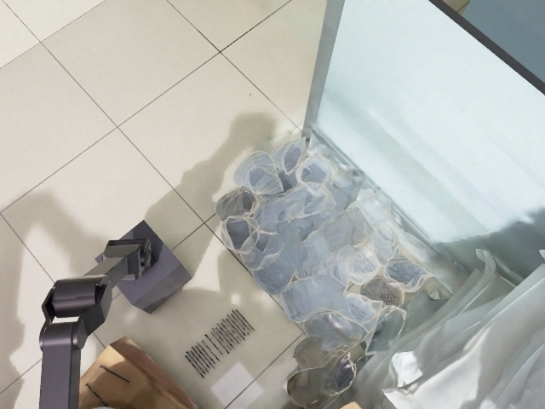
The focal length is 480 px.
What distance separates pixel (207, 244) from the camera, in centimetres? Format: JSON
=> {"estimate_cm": 131}
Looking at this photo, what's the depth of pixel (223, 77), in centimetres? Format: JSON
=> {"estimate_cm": 148}
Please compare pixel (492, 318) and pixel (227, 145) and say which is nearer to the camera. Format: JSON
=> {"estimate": "pixel (492, 318)"}
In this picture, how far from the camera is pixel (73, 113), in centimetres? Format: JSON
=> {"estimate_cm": 142}
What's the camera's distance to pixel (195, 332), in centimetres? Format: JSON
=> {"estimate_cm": 123}
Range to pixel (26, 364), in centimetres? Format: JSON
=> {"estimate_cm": 119}
